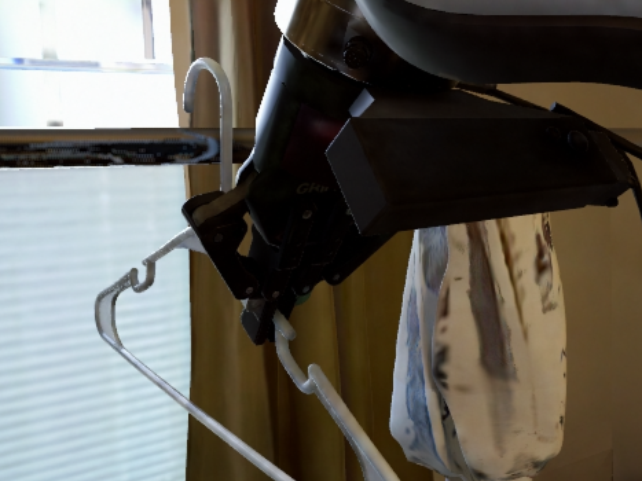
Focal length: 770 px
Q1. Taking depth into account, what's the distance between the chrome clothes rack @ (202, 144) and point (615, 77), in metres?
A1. 0.324 m.

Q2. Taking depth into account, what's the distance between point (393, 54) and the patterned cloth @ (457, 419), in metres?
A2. 0.353 m.

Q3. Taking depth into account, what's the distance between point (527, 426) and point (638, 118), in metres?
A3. 1.836 m.

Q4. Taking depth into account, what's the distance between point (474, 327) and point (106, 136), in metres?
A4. 0.297 m.

